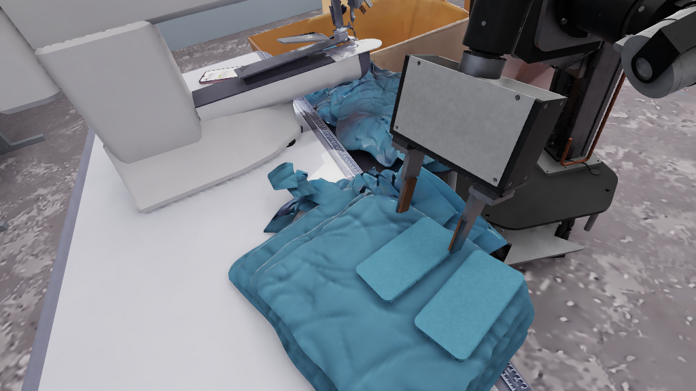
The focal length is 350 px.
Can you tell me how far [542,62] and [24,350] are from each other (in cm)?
201.8

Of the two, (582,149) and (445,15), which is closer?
(582,149)

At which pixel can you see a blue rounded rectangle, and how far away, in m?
(493, 283), 0.357 m

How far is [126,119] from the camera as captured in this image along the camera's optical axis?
0.577 metres

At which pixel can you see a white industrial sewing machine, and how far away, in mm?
[71,38], 496 mm

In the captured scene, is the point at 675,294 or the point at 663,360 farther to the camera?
the point at 675,294

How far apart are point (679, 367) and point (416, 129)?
1216 mm

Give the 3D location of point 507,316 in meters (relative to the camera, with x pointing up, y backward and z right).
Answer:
(-0.120, -0.343, 0.158)

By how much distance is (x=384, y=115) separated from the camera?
0.798 metres

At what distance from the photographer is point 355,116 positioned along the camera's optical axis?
0.834m

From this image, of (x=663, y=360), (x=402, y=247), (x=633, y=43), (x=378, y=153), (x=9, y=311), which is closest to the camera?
(x=402, y=247)

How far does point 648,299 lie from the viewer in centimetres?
113.3

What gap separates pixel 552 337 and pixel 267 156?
104.0 centimetres

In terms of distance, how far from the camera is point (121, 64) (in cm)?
52.8

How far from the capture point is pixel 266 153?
0.696 meters

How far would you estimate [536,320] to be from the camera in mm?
1137

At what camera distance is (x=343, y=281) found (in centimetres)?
39.5

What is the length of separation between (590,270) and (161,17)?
145.0cm

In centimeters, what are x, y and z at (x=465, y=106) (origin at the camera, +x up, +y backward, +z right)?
(7.8, -30.1, 10.2)
